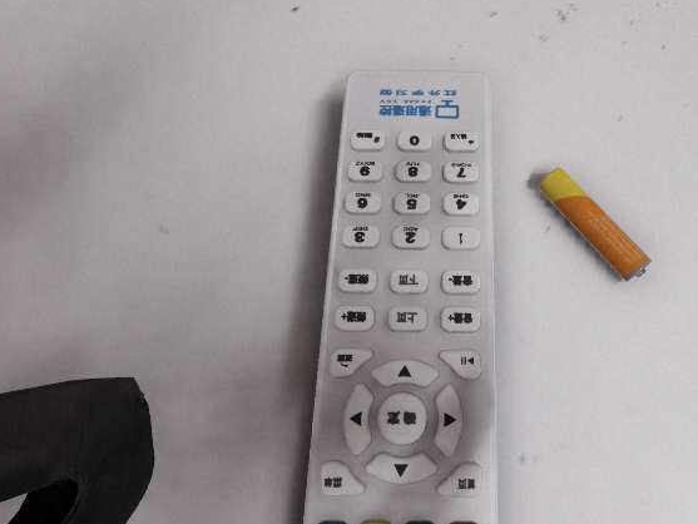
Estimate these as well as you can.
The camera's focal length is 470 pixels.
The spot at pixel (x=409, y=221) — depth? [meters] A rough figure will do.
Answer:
0.14 meters
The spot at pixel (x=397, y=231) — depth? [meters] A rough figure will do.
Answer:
0.13 meters
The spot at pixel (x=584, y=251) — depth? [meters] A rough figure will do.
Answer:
0.14 meters
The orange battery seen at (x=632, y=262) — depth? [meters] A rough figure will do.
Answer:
0.13 meters
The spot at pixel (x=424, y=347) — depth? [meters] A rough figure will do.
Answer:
0.12 meters
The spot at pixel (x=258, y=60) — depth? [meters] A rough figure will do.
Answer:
0.19 meters
